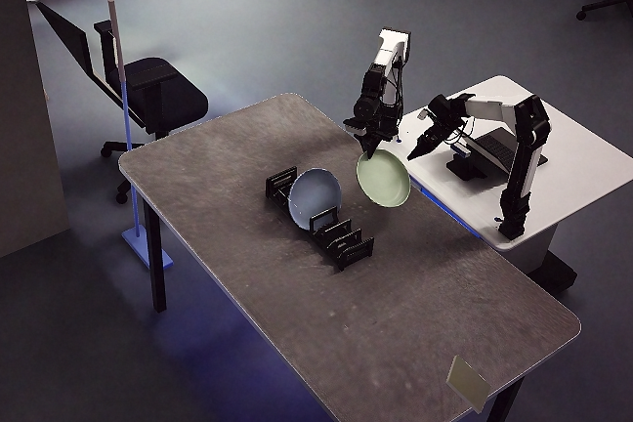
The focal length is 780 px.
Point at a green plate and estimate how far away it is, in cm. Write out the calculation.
Pixel: (381, 177)
Endpoints: (360, 155), (405, 200)
Size in pixels = √((405 − 360)² + (200 − 155)²) = 64 px
True size ≈ 19.6 cm
Depth = focal length × true size ÷ size in pixels = 780 × 19.6 ÷ 64 = 238.9 cm
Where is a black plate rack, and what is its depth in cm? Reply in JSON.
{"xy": [341, 255], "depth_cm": 226.1}
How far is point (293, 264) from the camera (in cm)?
231.6
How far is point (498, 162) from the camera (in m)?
2.538
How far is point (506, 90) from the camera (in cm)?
299.9
